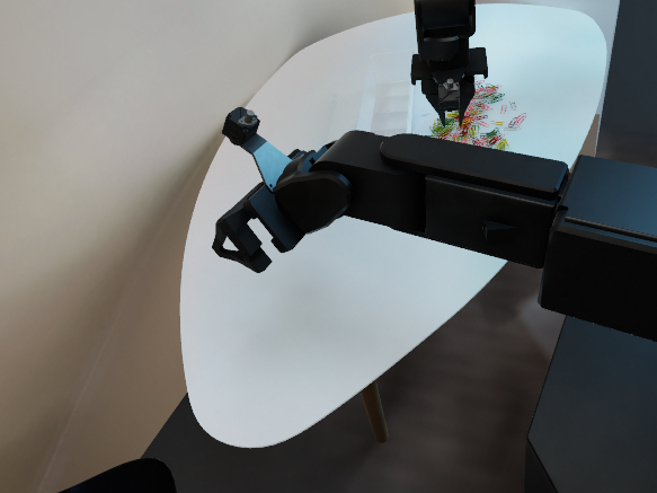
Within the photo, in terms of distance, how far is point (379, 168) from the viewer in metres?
0.446

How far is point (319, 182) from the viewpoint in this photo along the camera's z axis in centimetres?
47.2

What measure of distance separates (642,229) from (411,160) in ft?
0.571

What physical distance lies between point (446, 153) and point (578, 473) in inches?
20.22

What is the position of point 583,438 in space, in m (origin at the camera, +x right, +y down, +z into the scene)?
(0.346, 0.259, 0.729)

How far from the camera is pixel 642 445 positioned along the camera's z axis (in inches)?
27.73

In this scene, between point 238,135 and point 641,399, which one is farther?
point 641,399

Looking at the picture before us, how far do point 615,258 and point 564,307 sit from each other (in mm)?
60

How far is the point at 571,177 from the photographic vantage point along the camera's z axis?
382 mm

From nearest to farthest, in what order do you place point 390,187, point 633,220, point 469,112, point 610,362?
1. point 633,220
2. point 390,187
3. point 610,362
4. point 469,112

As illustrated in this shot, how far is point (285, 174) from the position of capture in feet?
1.699

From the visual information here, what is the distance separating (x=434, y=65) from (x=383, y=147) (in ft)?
1.041

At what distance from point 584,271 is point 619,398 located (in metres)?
0.500

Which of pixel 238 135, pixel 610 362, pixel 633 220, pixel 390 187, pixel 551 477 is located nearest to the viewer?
pixel 633 220

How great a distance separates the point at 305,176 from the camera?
480mm

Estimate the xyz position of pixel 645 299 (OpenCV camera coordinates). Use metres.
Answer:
(0.208, 0.035, 0.346)

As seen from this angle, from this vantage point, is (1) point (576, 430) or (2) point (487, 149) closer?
(2) point (487, 149)

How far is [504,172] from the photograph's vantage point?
40.2cm

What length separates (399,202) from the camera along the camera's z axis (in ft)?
1.488

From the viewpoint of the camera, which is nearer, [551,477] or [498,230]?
[498,230]

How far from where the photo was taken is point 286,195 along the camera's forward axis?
19.89 inches

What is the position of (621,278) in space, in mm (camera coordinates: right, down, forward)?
(192, 20, 346)

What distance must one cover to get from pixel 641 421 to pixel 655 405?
3.2cm
